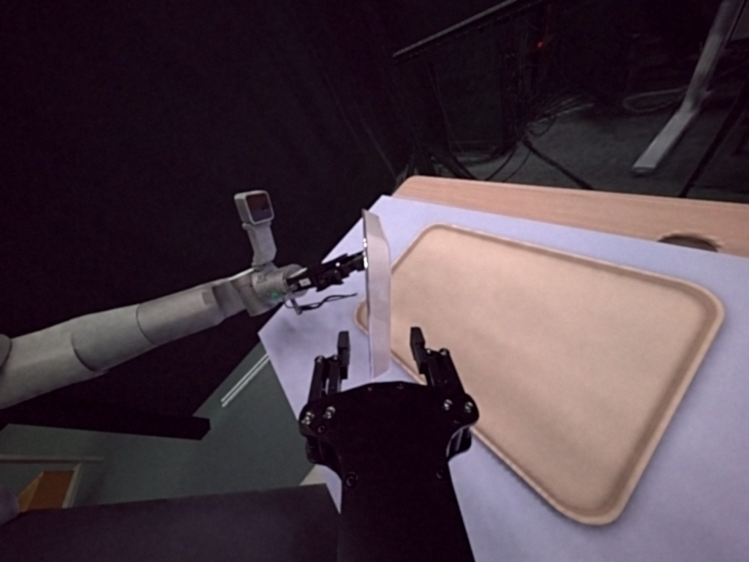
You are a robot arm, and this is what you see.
Relative to my fingertips, how far to the side is the white dish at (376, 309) in centimetres?
Answer: 0.3 centimetres to the left
How far forward until the jaws are level with the white dish in centimetres?
Answer: about 0.8 centimetres
Relative to the TCP, is point (634, 272) off to the right?
Answer: yes
Give the along-axis distance from the fingertip plane to point (658, 370). Measure in centimetres.
Answer: about 0.6 centimetres
Is point (658, 370) sitting left or right of the fingertips?
Answer: right
